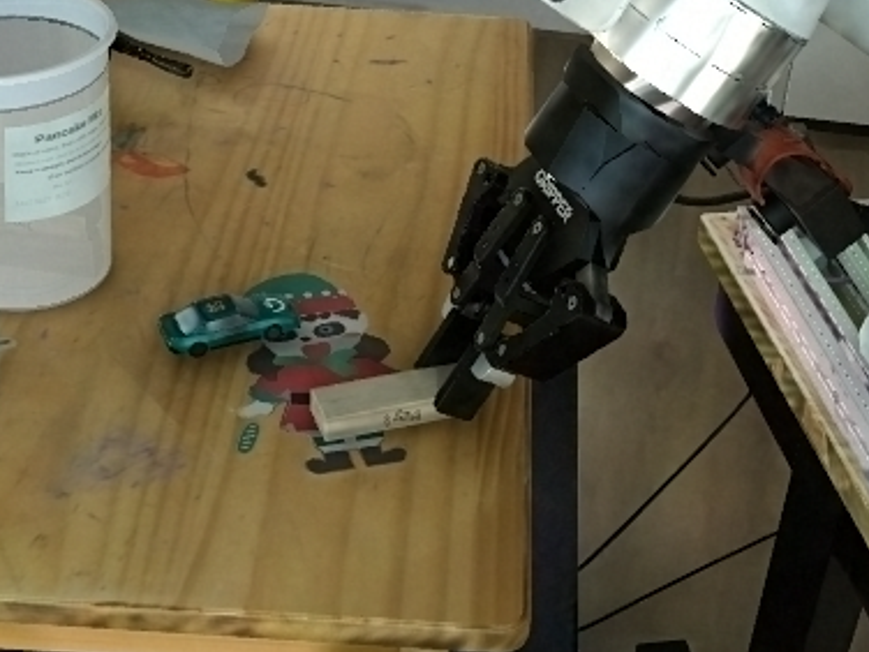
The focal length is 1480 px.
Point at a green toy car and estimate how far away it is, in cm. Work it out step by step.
Position in the image: (199, 336)
Edges: (161, 335), (294, 307)
Size in the image = sqrt((294 - 161)**2 + (335 - 307)**2) = 136 px
True size ~ 7.0 cm
Depth = focal length * true size / size in the image = 1480 * 7.0 / 136 = 76.2 cm
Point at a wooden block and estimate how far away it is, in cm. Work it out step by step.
Position in the image: (373, 401)
Edges: (313, 416), (436, 393)
Size in the image = sqrt((436 - 313)**2 + (416 - 393)**2) = 125 px
True size ~ 5.9 cm
Depth = focal length * true size / size in the image = 1480 * 5.9 / 125 = 69.9 cm
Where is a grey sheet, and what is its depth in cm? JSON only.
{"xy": [216, 26], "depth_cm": 99.5}
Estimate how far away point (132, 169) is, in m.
0.883
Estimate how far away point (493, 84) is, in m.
0.990
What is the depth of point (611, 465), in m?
2.135
